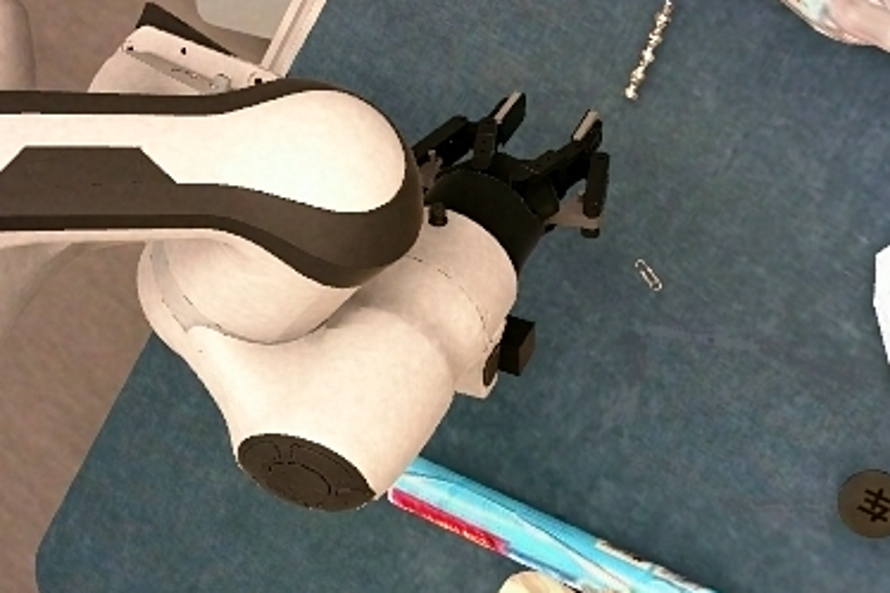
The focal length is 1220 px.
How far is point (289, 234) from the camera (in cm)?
53.2
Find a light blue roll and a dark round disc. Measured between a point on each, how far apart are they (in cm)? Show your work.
Light blue roll: at (491, 520), depth ≈ 100.0 cm
Dark round disc: at (881, 501), depth ≈ 92.7 cm
Offset across the image ≈ 30.1 cm
Depth offset = 100.0 - 92.7 = 7.3 cm
Distance = √(offset across the image² + depth offset²) = √(30.1² + 7.3²) = 31.0 cm
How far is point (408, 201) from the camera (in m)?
0.565
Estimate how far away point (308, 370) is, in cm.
60.6
